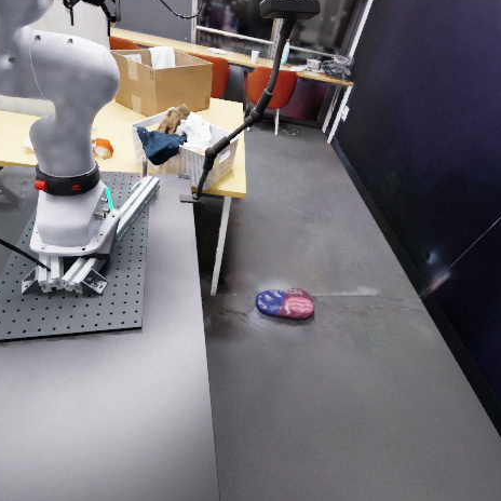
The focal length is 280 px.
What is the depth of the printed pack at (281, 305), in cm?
171.9
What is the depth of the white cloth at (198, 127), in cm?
125.5
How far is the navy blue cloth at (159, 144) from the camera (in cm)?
102.1
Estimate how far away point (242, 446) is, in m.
1.18
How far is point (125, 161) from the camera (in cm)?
124.1
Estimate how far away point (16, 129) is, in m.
1.29
